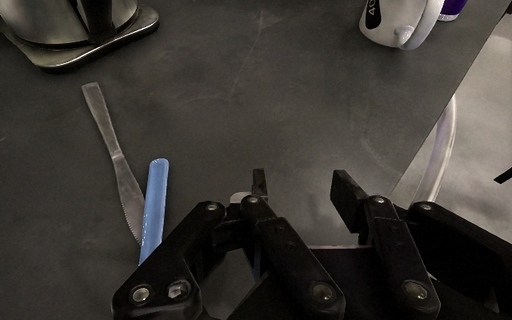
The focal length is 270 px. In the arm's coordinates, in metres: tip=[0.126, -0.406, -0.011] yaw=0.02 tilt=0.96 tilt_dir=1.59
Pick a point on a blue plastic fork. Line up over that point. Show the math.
Blue plastic fork: at (154, 222)
Spot straight below the gripper: (285, 218)
Gap right in the picture: about -0.105 m
Gap up in the picture: about -0.005 m
Picture right, in the arm's axes = (cos(yaw), sin(yaw)) = (cos(0.02), sin(0.02)) = (1.000, 0.020)
Picture up, in the arm's axes = (-sin(yaw), cos(yaw)) = (-0.020, 1.000)
Move = gap right * picture right + gap up * picture up = -0.105 * (1.000, 0.020) + (-0.005) * (-0.020, 1.000) = (-0.105, -0.007) m
Goal = tip + move = (0.126, -0.406) + (-0.105, -0.007) = (0.021, -0.413) m
Distance to move = sqrt((-0.105)^2 + (-0.007)^2) = 0.105 m
Lined up to begin with (within 0.02 m)? 0.105 >= 0.02, so no
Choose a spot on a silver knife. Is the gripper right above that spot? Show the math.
Silver knife: at (132, 204)
Spot straight below the gripper: (285, 218)
Gap right in the picture: about -0.127 m
Gap up in the picture: about 0.013 m
Picture right, in the arm's axes = (cos(yaw), sin(yaw)) = (cos(0.02), sin(0.02)) = (1.000, 0.020)
Picture up, in the arm's axes = (-sin(yaw), cos(yaw)) = (-0.020, 1.000)
Move = gap right * picture right + gap up * picture up = -0.127 * (1.000, 0.020) + 0.013 * (-0.020, 1.000) = (-0.127, 0.010) m
Goal = tip + move = (0.126, -0.406) + (-0.127, 0.010) = (-0.001, -0.396) m
Distance to move = sqrt((-0.127)^2 + 0.010^2) = 0.127 m
Lined up (within 0.02 m)? 0.127 >= 0.02, so no
